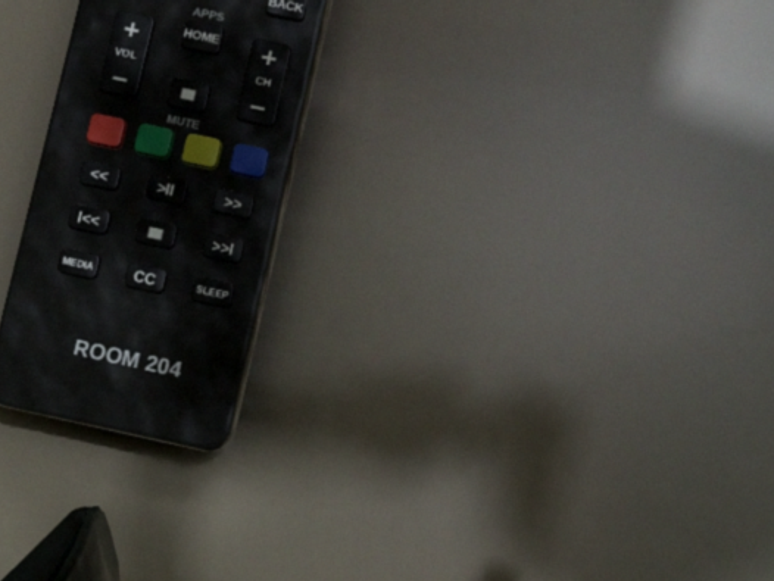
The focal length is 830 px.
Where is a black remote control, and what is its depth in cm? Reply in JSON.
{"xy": [171, 358], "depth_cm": 16.1}
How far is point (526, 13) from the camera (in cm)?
18.3
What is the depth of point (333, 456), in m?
0.175
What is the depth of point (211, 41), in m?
0.164
